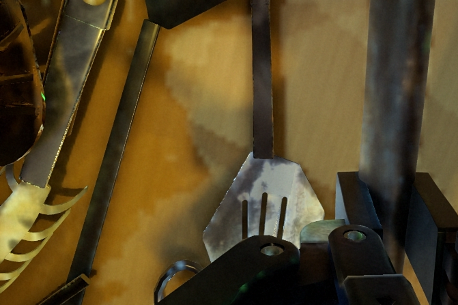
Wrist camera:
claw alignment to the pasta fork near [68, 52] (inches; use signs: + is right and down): [-4.6, -1.1]
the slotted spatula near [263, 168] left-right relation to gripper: left
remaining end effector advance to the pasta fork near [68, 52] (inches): 3.3
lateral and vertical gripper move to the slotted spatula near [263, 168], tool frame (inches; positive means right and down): [-1.4, 1.2]
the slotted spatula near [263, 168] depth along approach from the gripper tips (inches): 4.1
